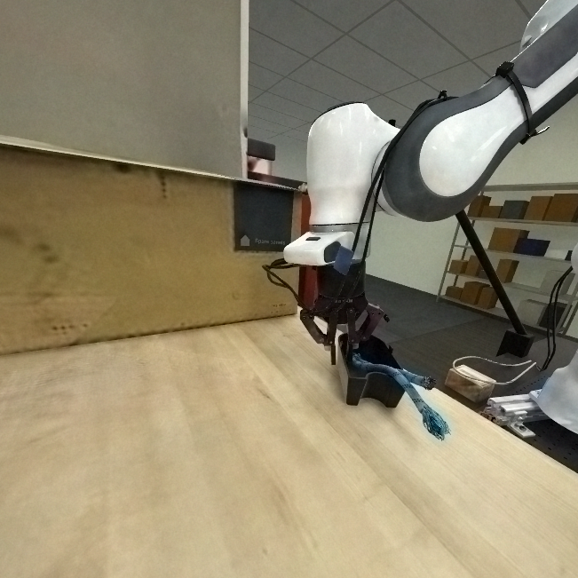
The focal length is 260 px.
In terms of distance to the camera, between the small carton at pixel (477, 388) and the blue rope at pixel (433, 415) the larger belongs to the small carton.
In terms of distance to the camera, between the spot at pixel (137, 529) and the spot at pixel (138, 20) the larger belongs to the spot at pixel (138, 20).
In terms of distance to the camera, between the spot at pixel (114, 225) and the spot at pixel (160, 22) the larger belongs to the spot at pixel (160, 22).
In terms of distance to the camera, between the spot at pixel (127, 28) and the spot at pixel (118, 217) the larger belongs to the spot at pixel (127, 28).
The distance separating the small carton at pixel (477, 388) and the blue rope at pixel (433, 415) is roughly 45.9 centimetres.
The spot at pixel (52, 88) has a depth from the camera of 90.7 centimetres.
In the real scene, the spot at pixel (52, 88) and the spot at pixel (137, 529) are separated by 115.0 centimetres, point to point.
